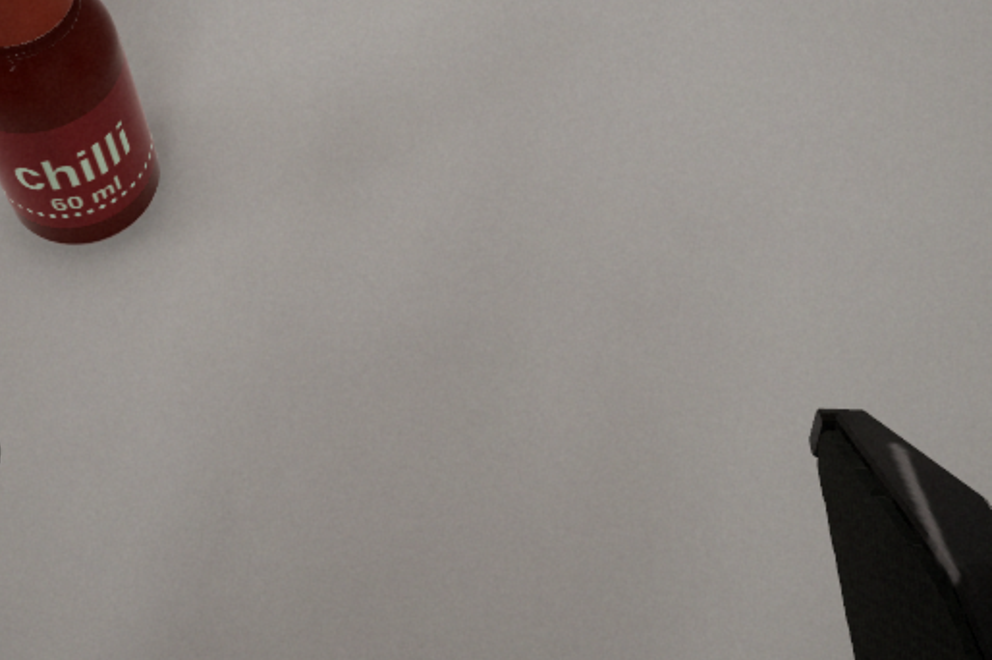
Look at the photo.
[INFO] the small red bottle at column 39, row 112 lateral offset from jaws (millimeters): left by 85
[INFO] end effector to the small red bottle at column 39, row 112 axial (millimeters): 172
